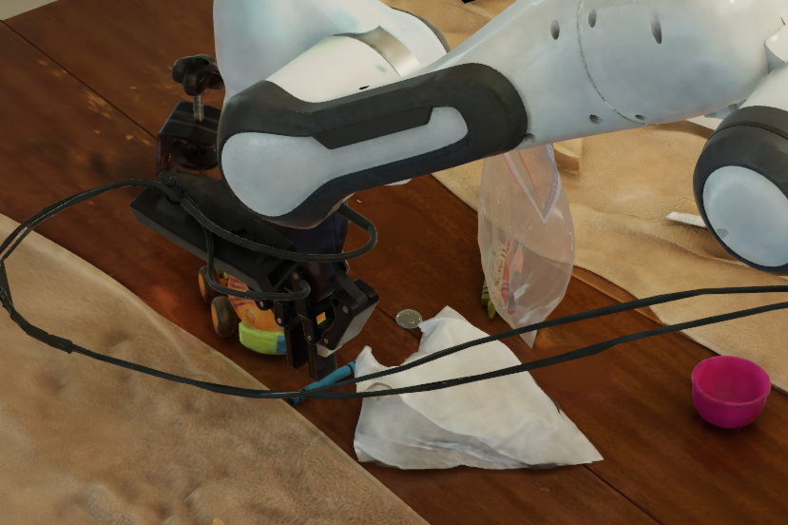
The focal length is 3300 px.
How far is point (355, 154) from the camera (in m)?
2.08
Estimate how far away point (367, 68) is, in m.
2.16
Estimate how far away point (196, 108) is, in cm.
259.7
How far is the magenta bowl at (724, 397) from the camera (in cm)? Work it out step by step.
Physical size ≈ 5.6 cm
Edges: (693, 383), (765, 403)
Size in pixels = √((765 - 693)² + (403 - 383)²) = 75 px
Depth = focal length × physical size / size in pixels = 3300 × 5.6 / 75 = 246.4 cm
